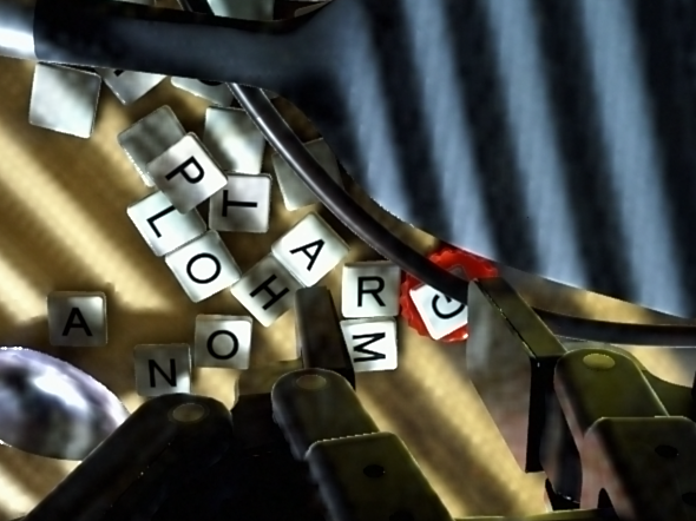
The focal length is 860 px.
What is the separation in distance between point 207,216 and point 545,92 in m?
0.108

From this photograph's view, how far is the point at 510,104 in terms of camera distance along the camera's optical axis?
233mm

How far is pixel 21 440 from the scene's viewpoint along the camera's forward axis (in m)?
0.283

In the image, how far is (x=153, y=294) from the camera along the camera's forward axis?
0.277 meters

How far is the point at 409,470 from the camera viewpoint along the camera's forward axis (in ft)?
0.315

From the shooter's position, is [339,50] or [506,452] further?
[506,452]

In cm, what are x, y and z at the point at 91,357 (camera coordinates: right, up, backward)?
(-8.7, -3.3, -28.3)

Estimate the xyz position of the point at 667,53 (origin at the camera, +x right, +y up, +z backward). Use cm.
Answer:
(7.7, 5.0, -21.9)

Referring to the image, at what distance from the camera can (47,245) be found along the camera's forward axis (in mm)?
267

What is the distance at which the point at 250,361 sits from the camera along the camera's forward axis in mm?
291

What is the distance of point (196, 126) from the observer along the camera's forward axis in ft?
0.850

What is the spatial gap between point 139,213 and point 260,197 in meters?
0.038

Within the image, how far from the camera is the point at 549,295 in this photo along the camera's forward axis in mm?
295

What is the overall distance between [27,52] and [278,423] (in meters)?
0.138

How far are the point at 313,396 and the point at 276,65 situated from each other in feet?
0.440

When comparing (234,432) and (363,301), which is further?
(363,301)
